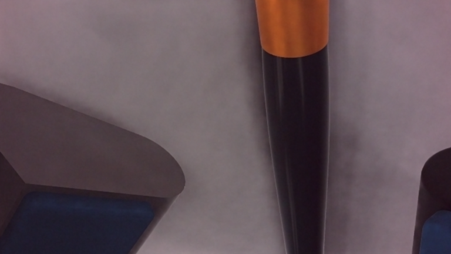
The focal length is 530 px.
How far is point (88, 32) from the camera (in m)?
0.100
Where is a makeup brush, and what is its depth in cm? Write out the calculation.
Position in the image: (297, 175)
Edge pixels: (267, 127), (329, 126)
Apparent size = √((329 - 267)² + (127 - 126)²) = 62 px
Physical size ≈ 1.2 cm
Distance = focal length · physical size / apparent size = 530 · 1.2 / 62 = 10.3 cm
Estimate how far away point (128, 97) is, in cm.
10.9
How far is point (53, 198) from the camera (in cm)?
6.4
